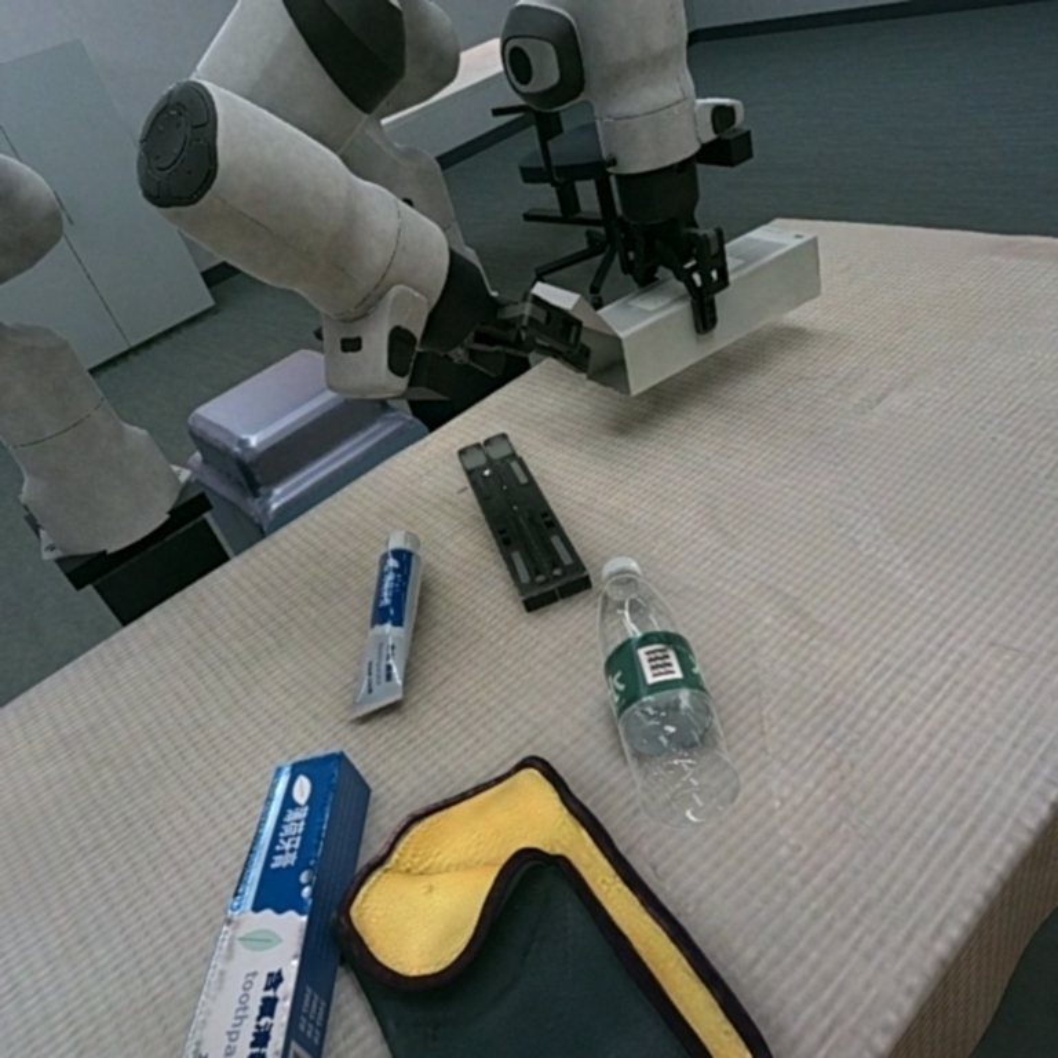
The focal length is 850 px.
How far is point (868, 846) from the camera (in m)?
0.48
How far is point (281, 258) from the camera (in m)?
0.49
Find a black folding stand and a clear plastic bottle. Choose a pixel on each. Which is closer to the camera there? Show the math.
Black folding stand: pixel (525, 537), depth ~ 76.3 cm
Clear plastic bottle: pixel (678, 739), depth ~ 49.5 cm
Comparison: 49.5 < 76.3
Closer: clear plastic bottle
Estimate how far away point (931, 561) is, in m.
0.64
